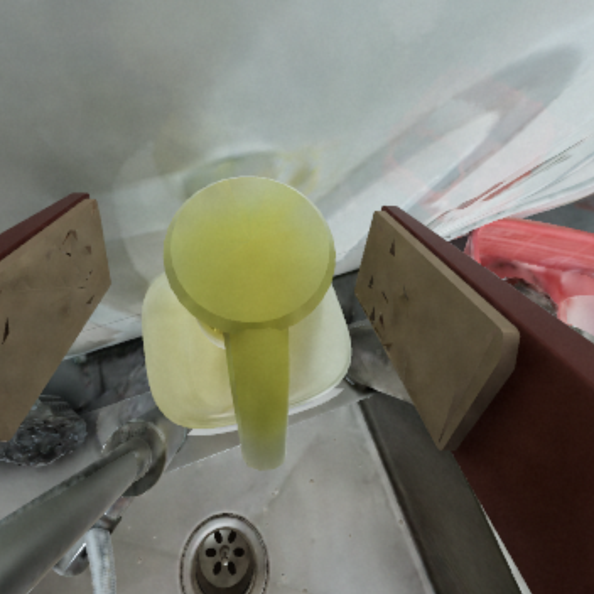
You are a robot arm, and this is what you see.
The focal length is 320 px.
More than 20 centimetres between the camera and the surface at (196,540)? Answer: yep
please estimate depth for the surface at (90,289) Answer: 6.0 centimetres
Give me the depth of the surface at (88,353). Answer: 30.5 centimetres
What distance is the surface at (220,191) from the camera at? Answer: 6.3 centimetres
